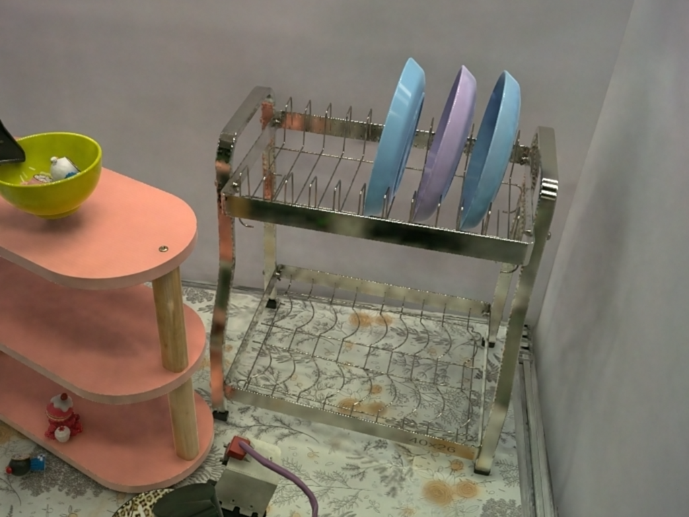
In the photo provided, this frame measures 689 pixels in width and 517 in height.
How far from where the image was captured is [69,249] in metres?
0.73

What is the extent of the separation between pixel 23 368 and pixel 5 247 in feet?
1.25

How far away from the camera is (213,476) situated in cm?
94.5

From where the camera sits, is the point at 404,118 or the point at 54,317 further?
the point at 54,317

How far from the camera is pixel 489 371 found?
1134 millimetres

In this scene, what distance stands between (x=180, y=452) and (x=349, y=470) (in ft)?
0.75

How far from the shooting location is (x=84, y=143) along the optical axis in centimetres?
76.8

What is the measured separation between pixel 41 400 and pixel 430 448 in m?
0.55

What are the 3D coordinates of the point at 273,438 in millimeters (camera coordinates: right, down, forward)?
(-101, 257, 1002)

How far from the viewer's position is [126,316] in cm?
90.2

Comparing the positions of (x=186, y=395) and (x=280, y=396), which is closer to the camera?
(x=186, y=395)

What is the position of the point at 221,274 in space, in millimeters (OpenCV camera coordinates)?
(-164, 21, 931)

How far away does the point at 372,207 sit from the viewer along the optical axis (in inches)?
32.63

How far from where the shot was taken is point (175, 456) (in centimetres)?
93.2

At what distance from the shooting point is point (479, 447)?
3.088 feet

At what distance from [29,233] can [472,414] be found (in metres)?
0.64

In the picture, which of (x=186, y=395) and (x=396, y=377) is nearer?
(x=186, y=395)

